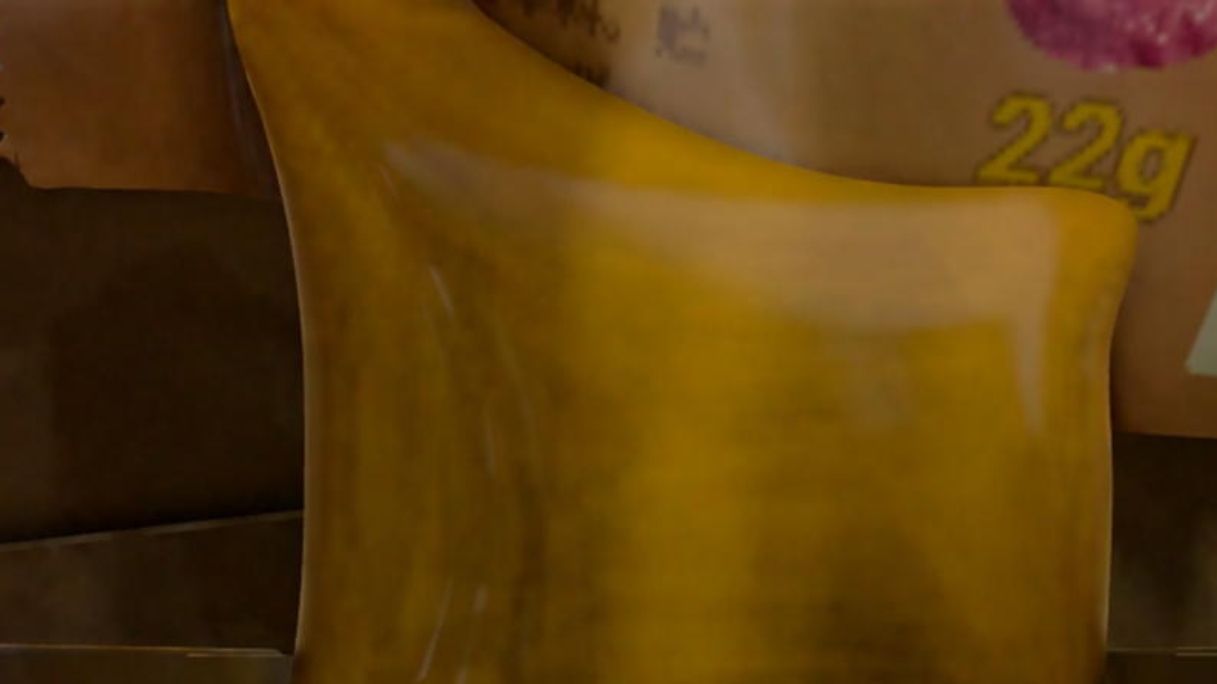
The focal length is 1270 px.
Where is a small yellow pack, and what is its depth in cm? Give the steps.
Pixel: (817, 591)
Edges: (305, 475), (1112, 493)
Apparent size = √((1112 − 305)² + (493 − 475)²) = 807 px
Physical size ≈ 5.3 cm
Distance from the camera = focal length × physical size ÷ apparent size = 1270 × 5.3 ÷ 807 = 8.3 cm
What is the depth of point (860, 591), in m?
0.082
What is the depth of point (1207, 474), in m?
0.132
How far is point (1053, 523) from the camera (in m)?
0.082
